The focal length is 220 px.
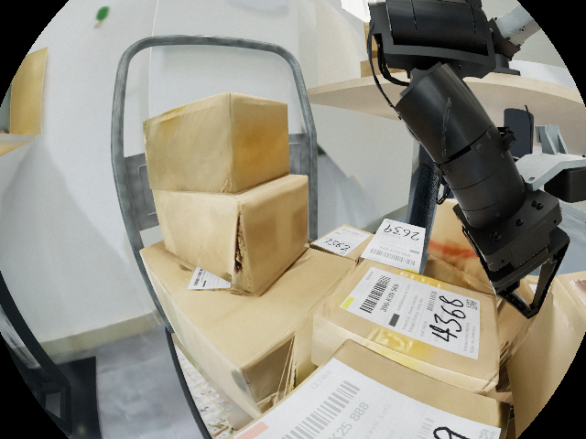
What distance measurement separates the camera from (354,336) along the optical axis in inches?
5.65

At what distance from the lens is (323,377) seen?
4.09 inches

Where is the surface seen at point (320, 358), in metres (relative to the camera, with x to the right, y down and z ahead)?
(0.027, 0.136, 0.181)

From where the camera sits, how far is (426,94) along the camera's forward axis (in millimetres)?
95

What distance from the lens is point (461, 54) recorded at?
7.7cm

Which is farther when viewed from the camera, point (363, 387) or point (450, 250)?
point (450, 250)

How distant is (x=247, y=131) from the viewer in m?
0.200

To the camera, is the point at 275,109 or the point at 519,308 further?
the point at 275,109

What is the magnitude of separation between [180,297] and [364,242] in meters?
0.361

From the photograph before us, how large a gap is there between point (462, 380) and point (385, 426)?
74 millimetres

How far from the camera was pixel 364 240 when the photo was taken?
0.448 meters

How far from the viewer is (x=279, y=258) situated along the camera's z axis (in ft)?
0.827

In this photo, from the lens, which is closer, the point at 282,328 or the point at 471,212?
the point at 471,212

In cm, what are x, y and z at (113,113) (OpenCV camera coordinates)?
(-33.1, -19.5, 26.6)

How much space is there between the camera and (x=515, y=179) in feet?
0.274

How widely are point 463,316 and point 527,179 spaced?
4.90 inches

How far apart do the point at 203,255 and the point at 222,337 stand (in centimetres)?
10.9
